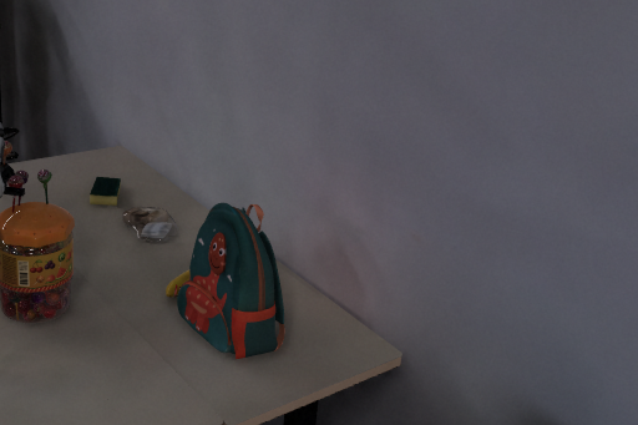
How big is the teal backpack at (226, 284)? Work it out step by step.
True size ≈ 30.6 cm
Edges: (214, 205), (239, 358)
Size in the image = sqrt((239 - 214)^2 + (358 - 205)^2) = 155 px
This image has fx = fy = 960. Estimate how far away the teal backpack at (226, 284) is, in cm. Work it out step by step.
Distance = focal length * true size / size in the image = 960 * 30.6 / 155 = 189.5 cm
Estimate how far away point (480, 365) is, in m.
1.824
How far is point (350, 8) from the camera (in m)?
1.910
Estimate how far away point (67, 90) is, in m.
2.994
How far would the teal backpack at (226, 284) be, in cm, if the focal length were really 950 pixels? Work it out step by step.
Distance = focal length * true size / size in the image = 950 * 30.6 / 155 = 187.5 cm
